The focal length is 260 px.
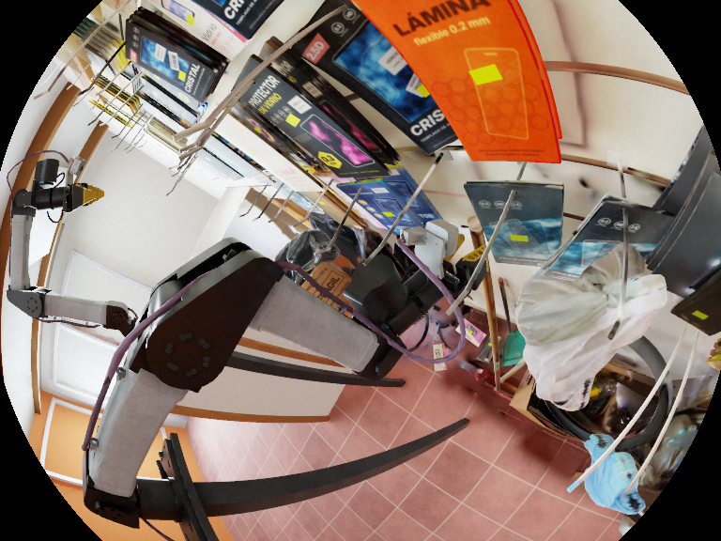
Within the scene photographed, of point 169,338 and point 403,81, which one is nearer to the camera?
point 169,338

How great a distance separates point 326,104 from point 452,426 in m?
1.279

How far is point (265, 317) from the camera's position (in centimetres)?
19.7

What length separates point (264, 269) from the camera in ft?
0.568

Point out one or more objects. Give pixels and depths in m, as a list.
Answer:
- metal display hooks (230, 96): 0.112 m
- orange screen protector pack (475, 53): 0.104 m
- wooden stick (489, 285): 0.481 m

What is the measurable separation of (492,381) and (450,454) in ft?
1.648

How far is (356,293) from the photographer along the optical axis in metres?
0.305

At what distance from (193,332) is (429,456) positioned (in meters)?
1.638

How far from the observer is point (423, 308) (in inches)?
14.77

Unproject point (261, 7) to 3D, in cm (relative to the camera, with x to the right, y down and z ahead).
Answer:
(-7.9, -21.0, 11.7)

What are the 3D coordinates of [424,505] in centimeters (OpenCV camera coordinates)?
(39.8, 145.6, 108.8)

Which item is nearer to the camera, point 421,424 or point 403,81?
point 403,81

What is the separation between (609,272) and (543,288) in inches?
6.15

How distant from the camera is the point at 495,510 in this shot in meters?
0.851

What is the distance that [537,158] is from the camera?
154 millimetres

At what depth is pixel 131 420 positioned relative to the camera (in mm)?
131

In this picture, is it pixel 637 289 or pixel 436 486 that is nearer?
pixel 637 289

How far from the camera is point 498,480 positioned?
0.946 metres
